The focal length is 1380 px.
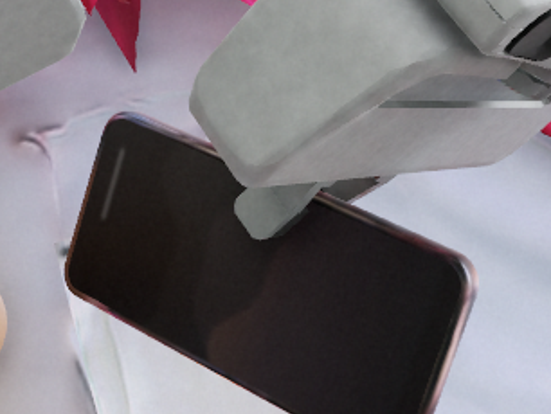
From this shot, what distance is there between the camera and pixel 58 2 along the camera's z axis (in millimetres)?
375

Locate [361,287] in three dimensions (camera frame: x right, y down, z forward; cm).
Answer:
(3.0, 2.8, 48.2)

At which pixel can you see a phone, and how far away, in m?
[335,359], 0.489 m

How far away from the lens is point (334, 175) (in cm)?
43.5

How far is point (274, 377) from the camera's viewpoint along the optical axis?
0.50m

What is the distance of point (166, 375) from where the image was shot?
1.984 ft

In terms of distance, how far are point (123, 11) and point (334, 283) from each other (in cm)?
20.8

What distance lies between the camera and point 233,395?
1.982 ft

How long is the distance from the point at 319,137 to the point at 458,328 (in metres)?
0.11

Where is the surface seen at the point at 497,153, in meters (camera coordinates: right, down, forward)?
(0.086, -0.021, 0.542)

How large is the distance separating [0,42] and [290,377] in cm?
18.2

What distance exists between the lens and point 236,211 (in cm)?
49.0

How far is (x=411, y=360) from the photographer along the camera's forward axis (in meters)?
0.47

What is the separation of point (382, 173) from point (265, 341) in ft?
0.26

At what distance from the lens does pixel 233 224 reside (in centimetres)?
50.8
